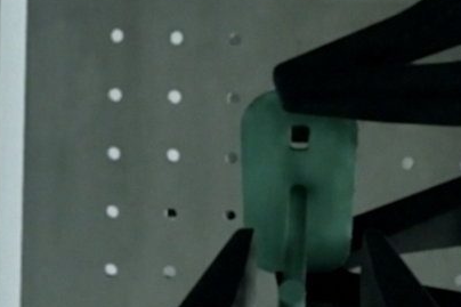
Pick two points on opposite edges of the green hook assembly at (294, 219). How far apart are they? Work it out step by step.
Real span ~ 2.3 cm
Opposite edges: (243, 216), (351, 224)
Span in pixels = sqrt((351 - 243)**2 + (224 - 216)**2) = 108 px
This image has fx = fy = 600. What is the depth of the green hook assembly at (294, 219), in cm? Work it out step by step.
Distance = focal length * real span / span in pixels = 600 * 2.3 / 108 = 12.8 cm
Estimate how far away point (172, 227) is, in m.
0.263
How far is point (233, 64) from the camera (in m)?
0.261
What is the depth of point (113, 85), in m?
0.260
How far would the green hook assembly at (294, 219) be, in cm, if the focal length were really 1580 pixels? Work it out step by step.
Distance = focal length * real span / span in pixels = 1580 * 2.3 / 108 = 33.6 cm
